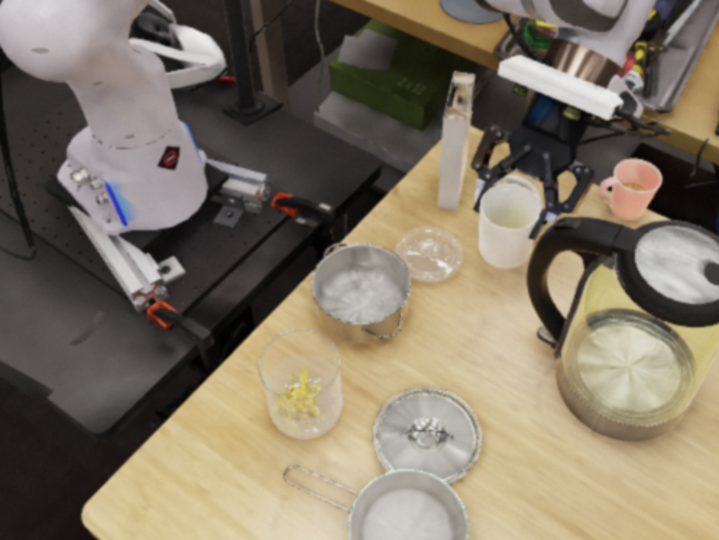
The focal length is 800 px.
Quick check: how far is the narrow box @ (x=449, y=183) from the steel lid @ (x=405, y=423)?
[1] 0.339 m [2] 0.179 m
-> 1
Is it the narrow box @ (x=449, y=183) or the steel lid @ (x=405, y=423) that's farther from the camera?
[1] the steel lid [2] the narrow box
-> 2
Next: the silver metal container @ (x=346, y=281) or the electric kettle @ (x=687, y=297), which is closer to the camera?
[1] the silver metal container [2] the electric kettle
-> 2
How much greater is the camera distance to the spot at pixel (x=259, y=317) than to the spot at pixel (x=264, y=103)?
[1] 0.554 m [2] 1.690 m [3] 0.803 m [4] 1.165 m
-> 1
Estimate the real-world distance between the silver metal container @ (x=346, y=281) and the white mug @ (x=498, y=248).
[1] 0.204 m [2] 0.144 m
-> 1
